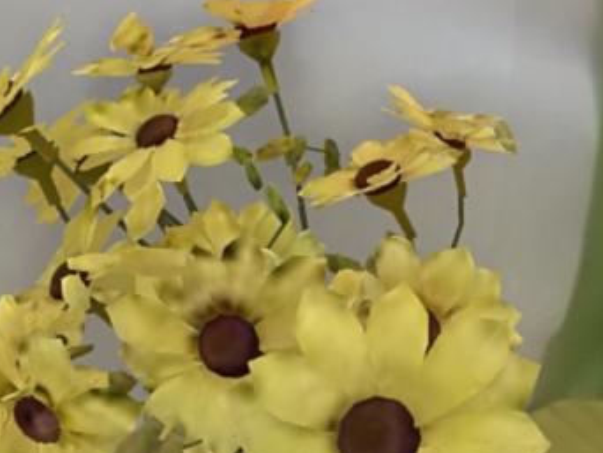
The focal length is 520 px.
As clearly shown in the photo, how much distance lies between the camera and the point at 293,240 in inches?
4.40

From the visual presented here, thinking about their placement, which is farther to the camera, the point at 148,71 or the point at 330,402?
the point at 148,71

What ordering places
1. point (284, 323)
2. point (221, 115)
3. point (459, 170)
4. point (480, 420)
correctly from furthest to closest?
point (459, 170) → point (221, 115) → point (284, 323) → point (480, 420)

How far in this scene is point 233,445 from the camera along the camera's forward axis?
0.246ft

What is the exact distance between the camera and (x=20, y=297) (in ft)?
0.33

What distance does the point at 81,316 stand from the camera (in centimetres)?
9.0

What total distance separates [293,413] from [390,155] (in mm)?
85

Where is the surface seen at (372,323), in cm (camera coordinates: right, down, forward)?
(0.9, 1.2, 6.2)

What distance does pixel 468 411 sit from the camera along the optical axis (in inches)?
2.35

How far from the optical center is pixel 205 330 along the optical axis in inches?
3.21

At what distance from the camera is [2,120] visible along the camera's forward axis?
0.09 m

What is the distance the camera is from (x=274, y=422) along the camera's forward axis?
0.207ft

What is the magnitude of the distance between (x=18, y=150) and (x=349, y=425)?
8.8 cm

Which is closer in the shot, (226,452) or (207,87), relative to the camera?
(226,452)

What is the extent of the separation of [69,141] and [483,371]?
10.6cm

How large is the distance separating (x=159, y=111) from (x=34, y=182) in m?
0.04

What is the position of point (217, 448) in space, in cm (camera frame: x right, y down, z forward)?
(-1.3, 3.4, 7.5)
